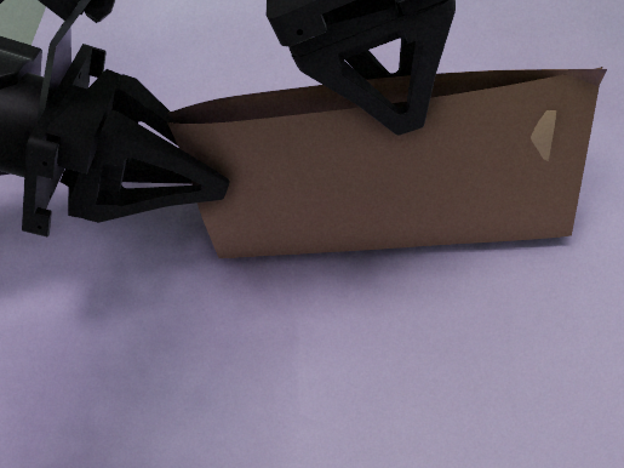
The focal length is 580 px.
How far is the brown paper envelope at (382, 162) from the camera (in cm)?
30.8
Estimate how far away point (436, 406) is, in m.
0.308
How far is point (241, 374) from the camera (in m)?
0.341
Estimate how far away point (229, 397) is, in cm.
33.4
